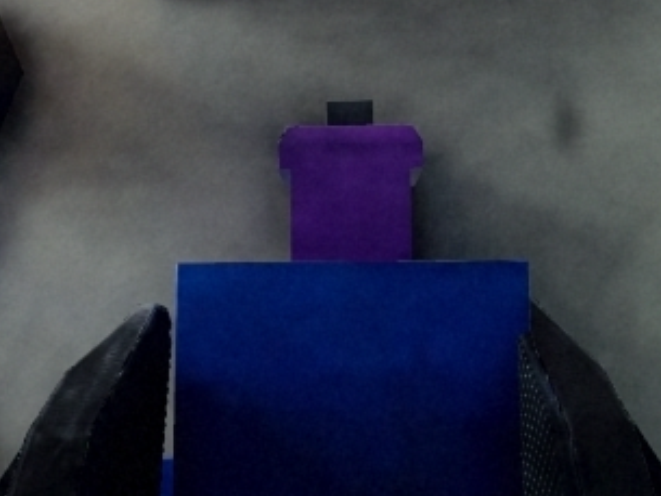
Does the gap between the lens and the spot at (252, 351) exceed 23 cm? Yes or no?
No.
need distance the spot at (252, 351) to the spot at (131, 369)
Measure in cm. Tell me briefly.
About 1.5 cm apart.
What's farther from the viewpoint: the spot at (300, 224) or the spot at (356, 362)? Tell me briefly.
Looks like the spot at (300, 224).
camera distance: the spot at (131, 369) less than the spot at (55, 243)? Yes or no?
Yes.
